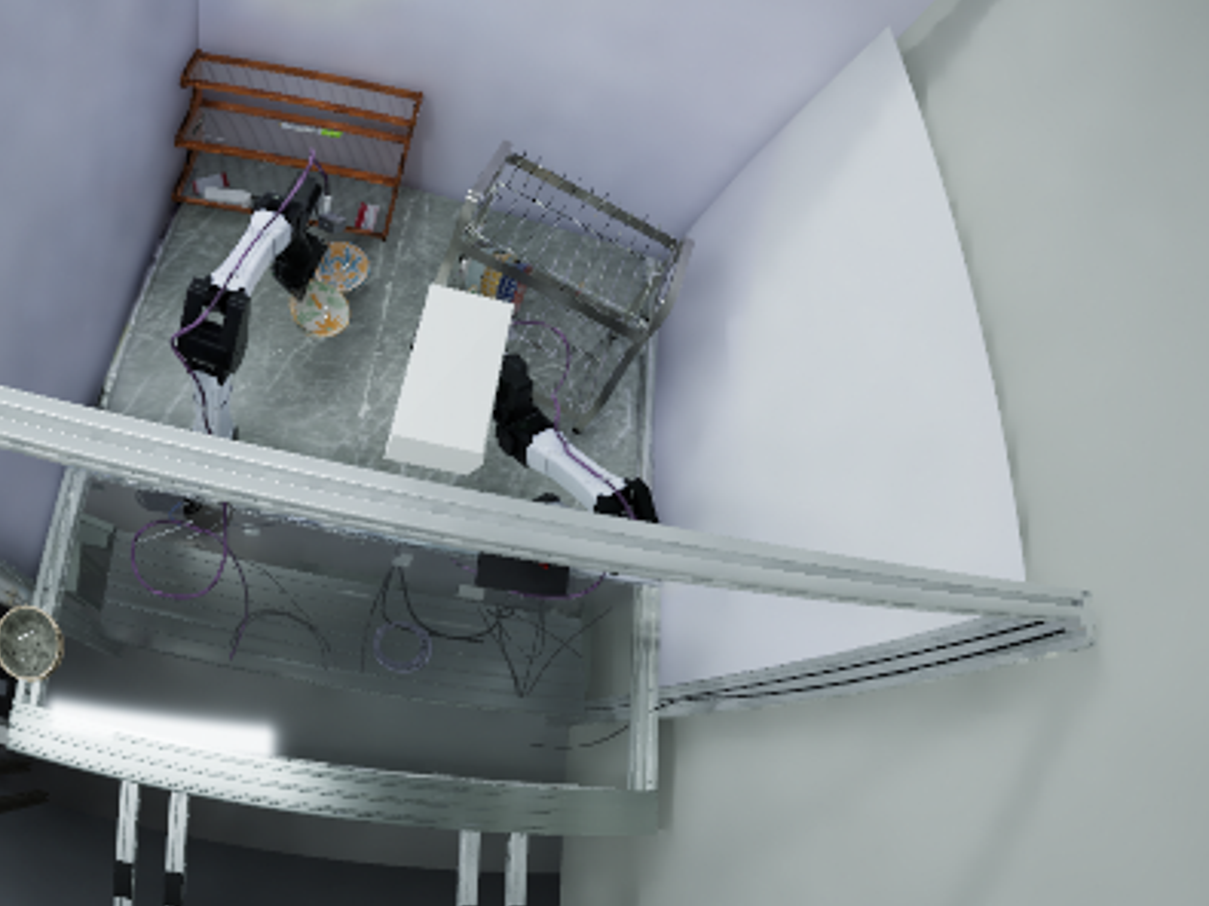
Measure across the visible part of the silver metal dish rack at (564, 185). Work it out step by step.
Physical size ~ 37.5 cm
Edges: (453, 238), (645, 342)
Size in the image = sqrt((645 - 453)**2 + (342 - 238)**2) = 218 px
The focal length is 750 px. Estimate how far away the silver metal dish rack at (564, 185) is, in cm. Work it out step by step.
Depth = focal length * physical size / size in the image = 750 * 37.5 / 218 = 129.0 cm
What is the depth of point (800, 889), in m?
1.011
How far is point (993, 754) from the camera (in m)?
0.771
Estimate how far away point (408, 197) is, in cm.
162.6
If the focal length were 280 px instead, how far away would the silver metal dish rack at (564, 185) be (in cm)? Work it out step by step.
Depth = focal length * physical size / size in the image = 280 * 37.5 / 218 = 48.2 cm
